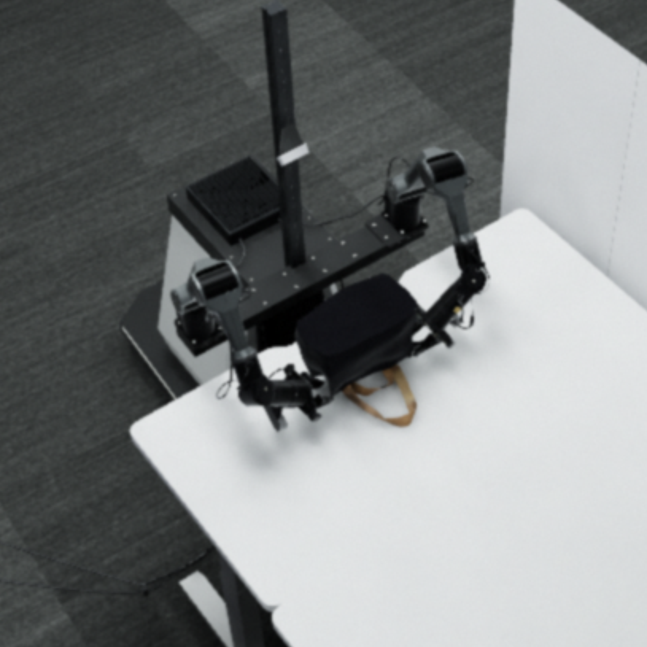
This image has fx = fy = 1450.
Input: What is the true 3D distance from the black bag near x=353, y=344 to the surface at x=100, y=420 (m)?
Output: 1.33 metres
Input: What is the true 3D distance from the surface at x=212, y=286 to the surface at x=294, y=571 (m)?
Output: 0.62 metres
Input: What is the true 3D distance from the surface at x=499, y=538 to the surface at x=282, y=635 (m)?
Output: 0.51 metres
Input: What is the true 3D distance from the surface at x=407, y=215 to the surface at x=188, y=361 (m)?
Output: 0.85 metres
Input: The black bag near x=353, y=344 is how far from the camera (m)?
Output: 3.19 metres
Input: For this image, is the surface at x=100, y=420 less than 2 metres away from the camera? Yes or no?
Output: No
